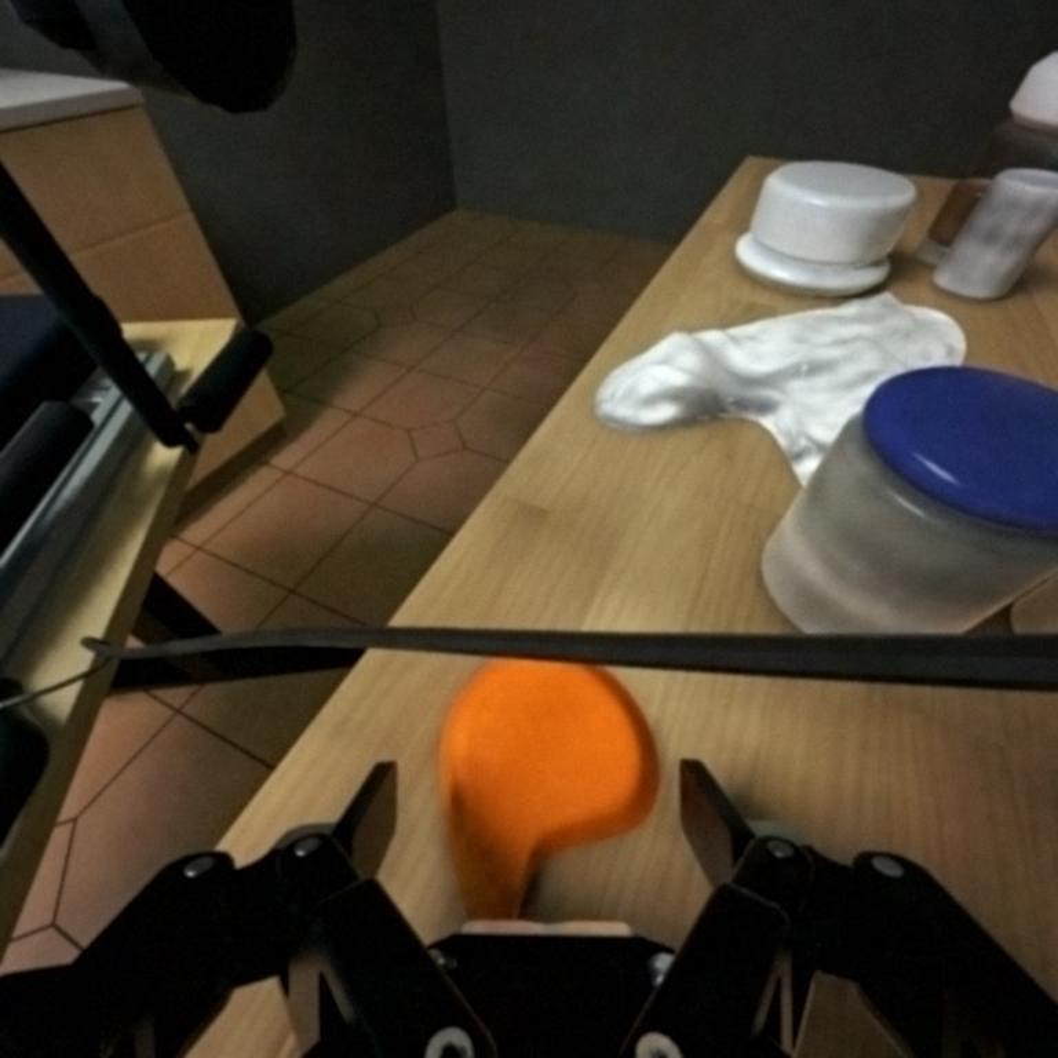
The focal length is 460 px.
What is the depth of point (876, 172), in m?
0.421
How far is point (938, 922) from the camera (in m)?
0.079
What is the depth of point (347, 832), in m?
0.107
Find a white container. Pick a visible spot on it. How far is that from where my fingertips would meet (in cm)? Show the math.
Where the fingertips would meet: at (539, 772), depth ≈ 15.5 cm
White container: at (853, 236), depth ≈ 38.9 cm
Forward = object depth − fingertip depth = 38.9 − 15.5 = 23.4 cm
Right of the fingertips ≈ 26.9 cm
Down from the fingertips ≈ -32.7 cm
Distance = √(forward² + right² + down²) = √(23.4² + 26.9² + (-32.7)²) = 48.4 cm
